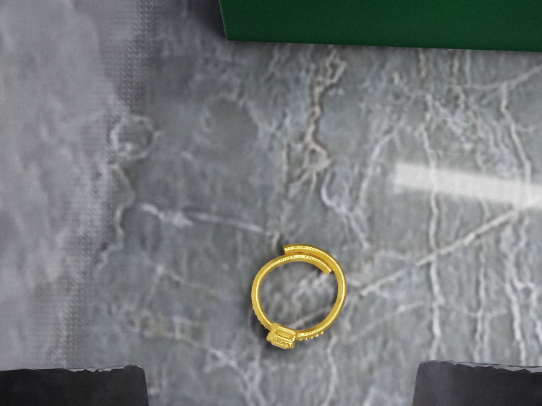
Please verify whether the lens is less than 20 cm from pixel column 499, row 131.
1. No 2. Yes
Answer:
2
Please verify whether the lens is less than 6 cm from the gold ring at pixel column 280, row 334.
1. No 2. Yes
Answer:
1
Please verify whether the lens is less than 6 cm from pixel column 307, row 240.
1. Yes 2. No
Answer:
2
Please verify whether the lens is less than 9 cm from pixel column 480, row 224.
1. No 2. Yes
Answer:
1
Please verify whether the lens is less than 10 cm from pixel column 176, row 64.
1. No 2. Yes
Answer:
1
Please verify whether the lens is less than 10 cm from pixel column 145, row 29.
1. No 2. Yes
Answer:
1
